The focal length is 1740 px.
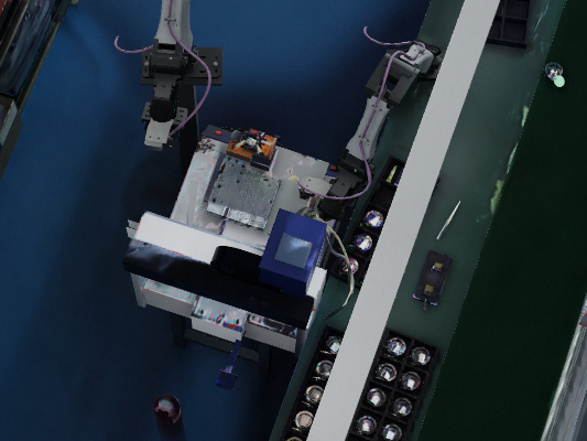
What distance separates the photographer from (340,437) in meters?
3.33

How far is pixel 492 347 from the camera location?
14.066ft

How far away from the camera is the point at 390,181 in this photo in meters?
4.41

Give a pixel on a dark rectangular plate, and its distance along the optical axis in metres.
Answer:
(432, 276), 4.331 metres

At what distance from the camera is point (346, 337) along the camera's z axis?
3.39 metres

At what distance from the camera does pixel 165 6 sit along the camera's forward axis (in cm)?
404.5

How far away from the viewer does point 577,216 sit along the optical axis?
4402 millimetres

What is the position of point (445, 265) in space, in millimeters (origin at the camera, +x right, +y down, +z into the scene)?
(380, 111, 4341)

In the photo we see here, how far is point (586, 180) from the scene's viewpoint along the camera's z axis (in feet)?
14.55

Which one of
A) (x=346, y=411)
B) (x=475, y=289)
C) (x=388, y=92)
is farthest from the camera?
(x=475, y=289)

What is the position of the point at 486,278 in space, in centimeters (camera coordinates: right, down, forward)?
(48.2, 14.5, 434.4)

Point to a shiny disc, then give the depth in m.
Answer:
(358, 245), 4.350 m

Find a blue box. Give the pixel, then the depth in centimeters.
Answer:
(281, 259), 394.9 centimeters

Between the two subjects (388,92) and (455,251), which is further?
(455,251)

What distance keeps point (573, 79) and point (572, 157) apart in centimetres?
21.5

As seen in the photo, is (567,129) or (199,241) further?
(567,129)

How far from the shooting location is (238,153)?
14.519 ft

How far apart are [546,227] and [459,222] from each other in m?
0.22

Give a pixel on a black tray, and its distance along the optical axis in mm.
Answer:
(403,363), 4238 mm

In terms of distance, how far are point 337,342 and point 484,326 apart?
0.37m

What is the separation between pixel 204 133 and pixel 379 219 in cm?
52.2
